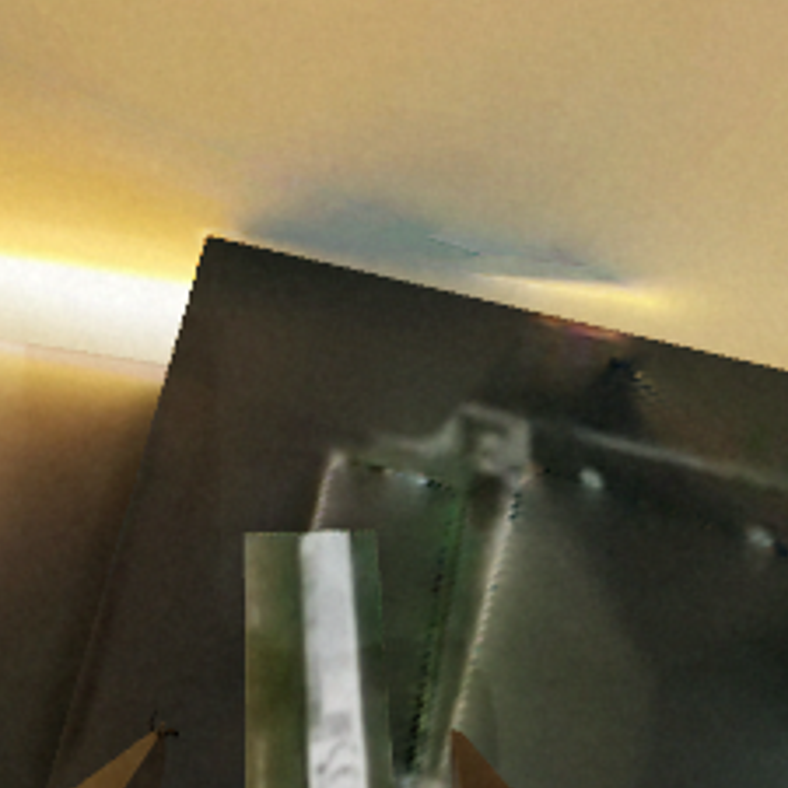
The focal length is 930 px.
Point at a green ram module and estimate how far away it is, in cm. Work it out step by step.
Location: (327, 716)
Edges: (245, 712), (388, 712)
Apparent span = 388 - 245 = 143 px
Actual span ~ 2.8 cm
Depth = focal length * actual span / apparent span = 930 * 2.8 / 143 = 18.2 cm
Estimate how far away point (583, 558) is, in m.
0.196
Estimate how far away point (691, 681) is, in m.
0.186
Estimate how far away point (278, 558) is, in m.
0.193
